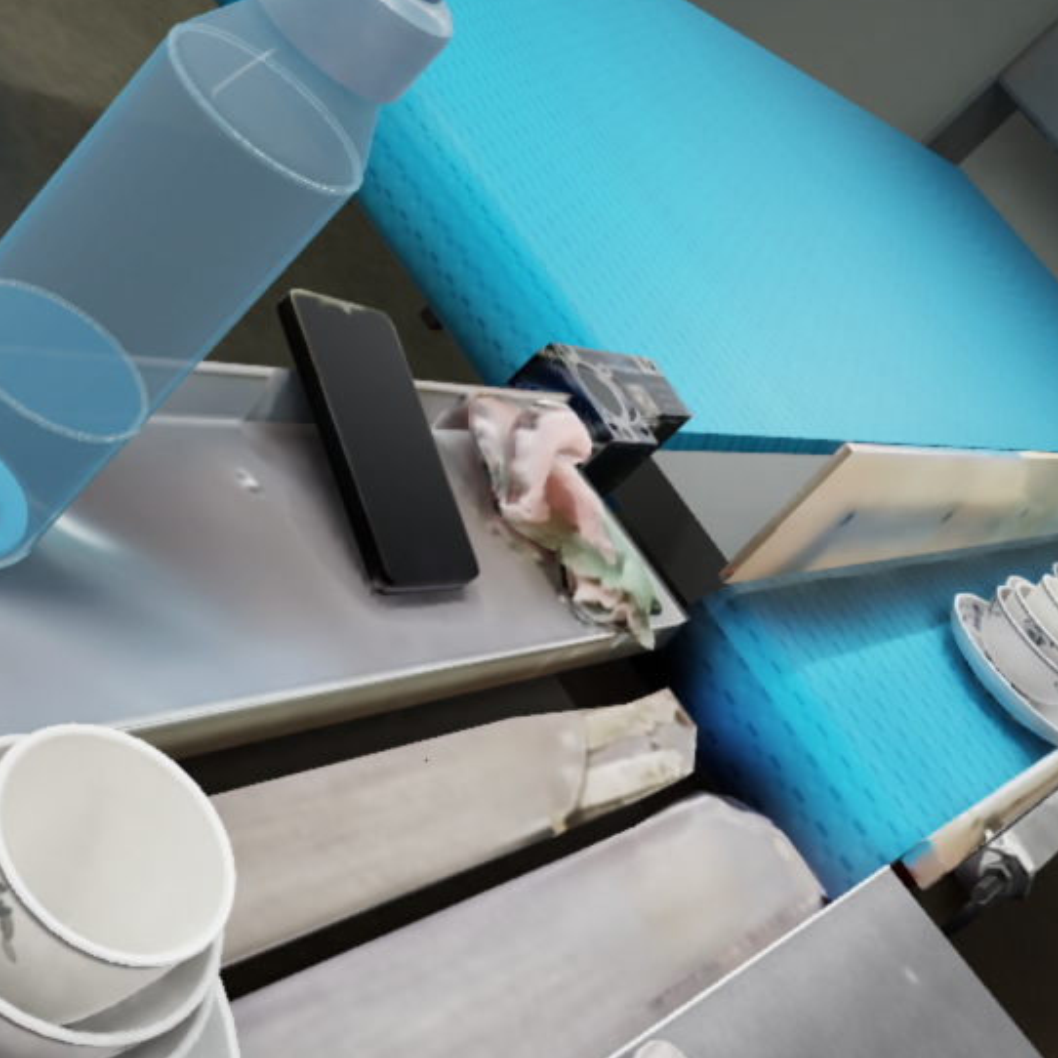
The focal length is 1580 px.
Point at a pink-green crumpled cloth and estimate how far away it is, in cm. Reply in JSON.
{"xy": [625, 586], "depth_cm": 84.6}
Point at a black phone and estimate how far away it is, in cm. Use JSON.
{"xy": [362, 340], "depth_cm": 76.5}
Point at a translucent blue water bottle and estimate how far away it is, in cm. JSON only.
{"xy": [241, 164], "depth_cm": 44.9}
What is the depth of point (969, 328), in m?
2.574
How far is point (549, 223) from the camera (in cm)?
134.7
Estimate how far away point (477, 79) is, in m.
1.484
